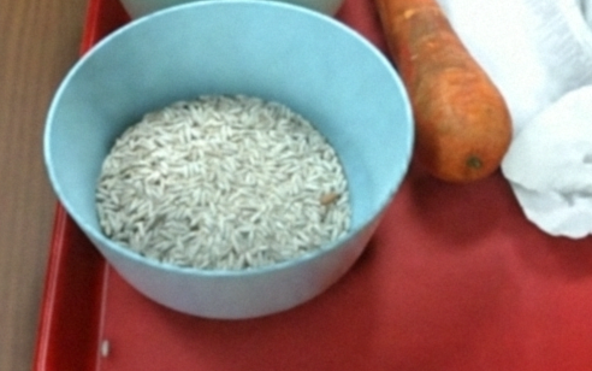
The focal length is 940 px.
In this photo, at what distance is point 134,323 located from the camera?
314 millimetres

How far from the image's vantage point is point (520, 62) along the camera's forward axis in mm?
375

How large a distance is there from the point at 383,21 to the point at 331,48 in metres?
0.055

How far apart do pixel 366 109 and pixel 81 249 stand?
0.112 m

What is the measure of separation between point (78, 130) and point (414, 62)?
0.414ft

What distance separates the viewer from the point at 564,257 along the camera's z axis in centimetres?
33.1

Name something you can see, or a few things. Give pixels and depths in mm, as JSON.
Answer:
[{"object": "orange carrot", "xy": [462, 92], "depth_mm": 330}, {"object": "light blue bowl", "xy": [82, 110], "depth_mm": 326}]

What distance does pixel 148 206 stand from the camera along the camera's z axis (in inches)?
12.71

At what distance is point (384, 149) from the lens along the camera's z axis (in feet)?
1.074

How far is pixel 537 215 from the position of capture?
1.071 ft

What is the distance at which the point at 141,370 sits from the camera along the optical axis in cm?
30.4

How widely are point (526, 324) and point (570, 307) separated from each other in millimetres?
17

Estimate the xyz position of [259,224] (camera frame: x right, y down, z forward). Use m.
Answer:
(-0.013, 0.013, 0.324)

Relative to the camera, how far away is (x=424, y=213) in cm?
34.3

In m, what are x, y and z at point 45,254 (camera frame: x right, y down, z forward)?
(-0.090, 0.025, 0.337)
